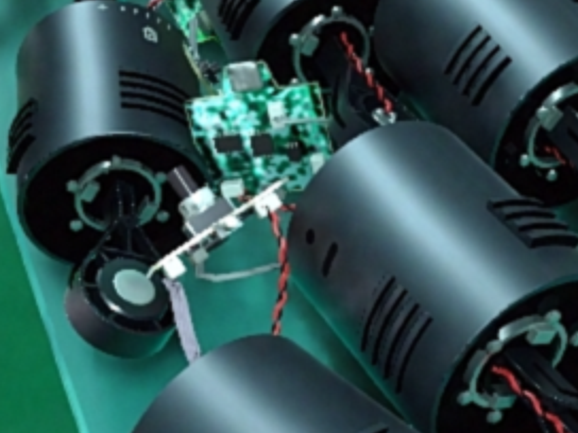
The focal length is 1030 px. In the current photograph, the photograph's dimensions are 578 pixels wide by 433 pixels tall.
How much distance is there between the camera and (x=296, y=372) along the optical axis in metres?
0.211

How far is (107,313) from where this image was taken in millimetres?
267

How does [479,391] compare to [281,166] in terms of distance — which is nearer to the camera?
[479,391]

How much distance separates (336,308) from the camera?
23.4 cm

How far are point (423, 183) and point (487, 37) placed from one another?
0.166 feet

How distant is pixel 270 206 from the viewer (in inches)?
9.69

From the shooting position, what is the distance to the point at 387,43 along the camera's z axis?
0.292 meters

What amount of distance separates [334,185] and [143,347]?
0.223ft

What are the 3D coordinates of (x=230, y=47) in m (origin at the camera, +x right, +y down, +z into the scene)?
(-0.017, -0.050, 0.315)

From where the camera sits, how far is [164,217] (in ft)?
1.021

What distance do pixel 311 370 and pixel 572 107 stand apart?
0.356 feet

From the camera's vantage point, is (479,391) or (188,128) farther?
(188,128)

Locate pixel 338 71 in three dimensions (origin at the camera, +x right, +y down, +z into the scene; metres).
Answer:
(0.015, -0.042, 0.302)

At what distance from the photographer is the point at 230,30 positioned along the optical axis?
306mm

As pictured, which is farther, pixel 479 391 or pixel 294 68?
pixel 294 68

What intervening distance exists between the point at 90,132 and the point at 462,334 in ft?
0.422

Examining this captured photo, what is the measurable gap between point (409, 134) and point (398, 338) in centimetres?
5.5

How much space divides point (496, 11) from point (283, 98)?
6.4cm

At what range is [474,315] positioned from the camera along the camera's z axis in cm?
20.1

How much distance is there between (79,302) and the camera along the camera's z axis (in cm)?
26.5

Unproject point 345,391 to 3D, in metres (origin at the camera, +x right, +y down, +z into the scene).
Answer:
(0.012, 0.036, 0.210)
